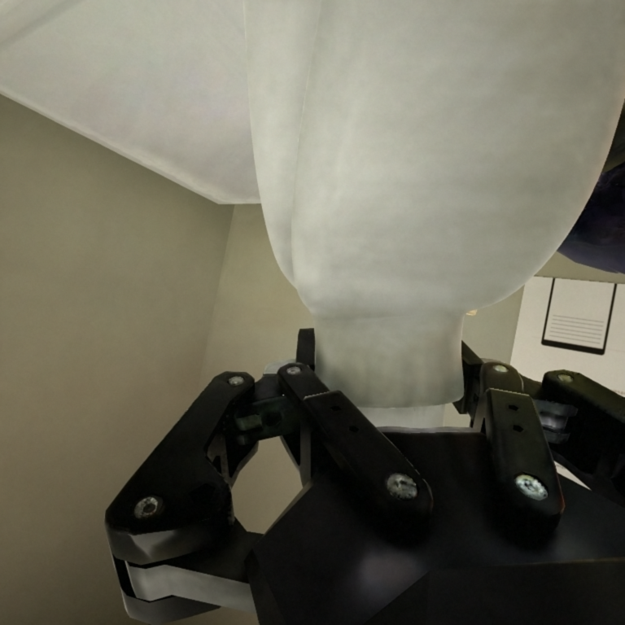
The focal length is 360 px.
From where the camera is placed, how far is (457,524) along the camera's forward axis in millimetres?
68

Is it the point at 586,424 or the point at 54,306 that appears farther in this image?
the point at 54,306

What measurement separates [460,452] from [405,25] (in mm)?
88

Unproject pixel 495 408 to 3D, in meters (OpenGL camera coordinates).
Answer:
(0.047, -0.025, -0.092)

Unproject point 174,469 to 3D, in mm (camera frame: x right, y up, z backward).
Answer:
(-30, -34, -78)

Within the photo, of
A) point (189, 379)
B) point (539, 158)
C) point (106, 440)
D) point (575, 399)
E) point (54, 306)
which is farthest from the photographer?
point (189, 379)

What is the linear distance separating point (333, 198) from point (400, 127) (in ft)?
0.058

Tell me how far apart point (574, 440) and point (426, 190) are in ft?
0.346

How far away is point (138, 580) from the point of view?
0.068 metres

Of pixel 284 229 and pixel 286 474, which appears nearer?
pixel 284 229

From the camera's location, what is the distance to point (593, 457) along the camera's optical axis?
0.358 feet

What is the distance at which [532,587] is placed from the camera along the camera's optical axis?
36 millimetres

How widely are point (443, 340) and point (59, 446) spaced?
111.0 cm

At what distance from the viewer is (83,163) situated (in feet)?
2.837

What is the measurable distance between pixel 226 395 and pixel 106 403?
107.7 cm

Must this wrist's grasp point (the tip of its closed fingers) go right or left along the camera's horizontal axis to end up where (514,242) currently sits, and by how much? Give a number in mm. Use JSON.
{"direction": "right", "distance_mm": 17}

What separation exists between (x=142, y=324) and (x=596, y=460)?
1112 mm

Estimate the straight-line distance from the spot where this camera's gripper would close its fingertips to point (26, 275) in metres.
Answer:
0.933

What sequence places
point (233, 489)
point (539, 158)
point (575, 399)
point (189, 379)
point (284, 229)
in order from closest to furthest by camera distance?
point (539, 158)
point (575, 399)
point (284, 229)
point (233, 489)
point (189, 379)

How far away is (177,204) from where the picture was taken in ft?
3.562

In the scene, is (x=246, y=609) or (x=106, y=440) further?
(x=106, y=440)

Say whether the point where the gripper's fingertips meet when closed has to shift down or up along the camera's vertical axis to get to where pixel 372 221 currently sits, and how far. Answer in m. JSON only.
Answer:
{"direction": "up", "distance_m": 0.034}

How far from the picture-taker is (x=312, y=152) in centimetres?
6.9

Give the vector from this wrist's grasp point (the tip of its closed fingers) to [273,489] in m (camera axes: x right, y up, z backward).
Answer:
(-0.144, -0.508, -0.883)

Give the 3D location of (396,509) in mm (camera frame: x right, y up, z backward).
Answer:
(15, -36, -65)

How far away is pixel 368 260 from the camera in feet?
0.281

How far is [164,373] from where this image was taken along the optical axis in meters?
1.140
